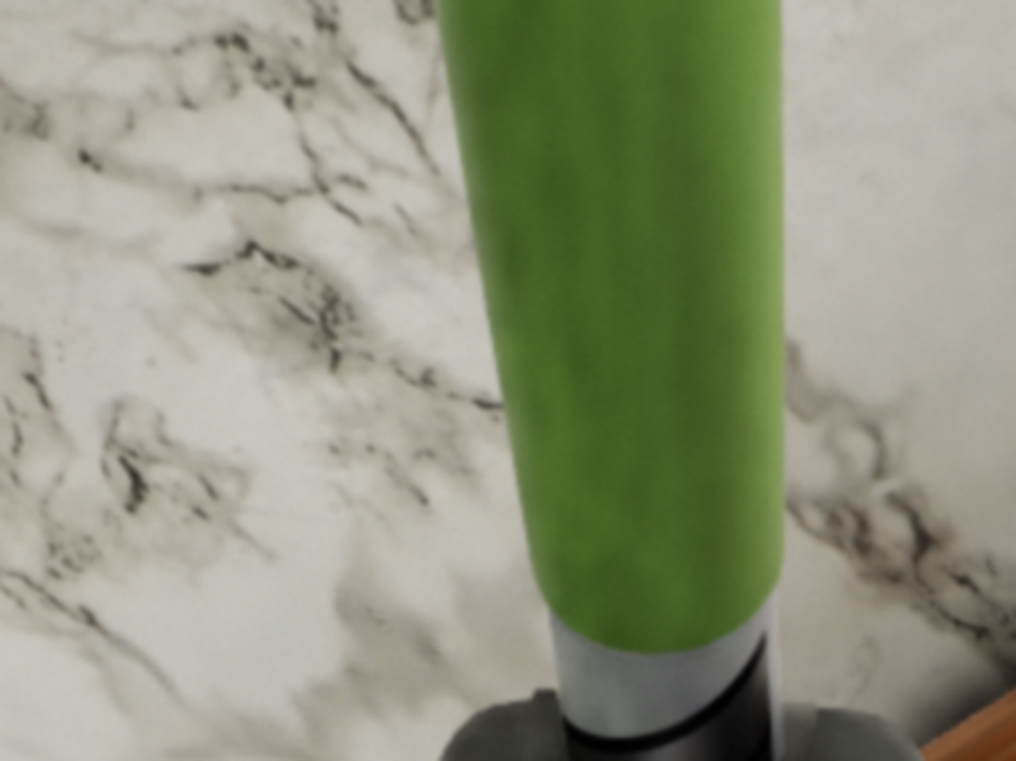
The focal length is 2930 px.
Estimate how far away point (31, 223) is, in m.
0.386
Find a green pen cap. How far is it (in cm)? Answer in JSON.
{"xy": [650, 77], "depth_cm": 9.6}
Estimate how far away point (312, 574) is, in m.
0.433
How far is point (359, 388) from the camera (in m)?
0.411
